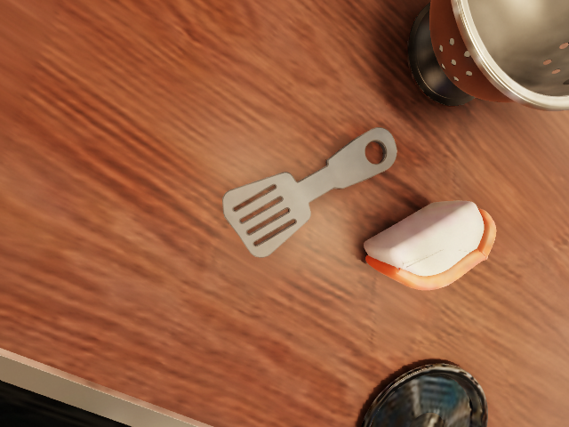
* **point 301,323 → the gray slotted spatula @ 322,181 length (millimeters):** 81
* **point 21,222 → point 4,68 length (millimeters):** 64
* **point 362,235 → point 76,66 length (millimeters):** 158
* **point 436,177 → point 512,341 length (millimeters):** 137
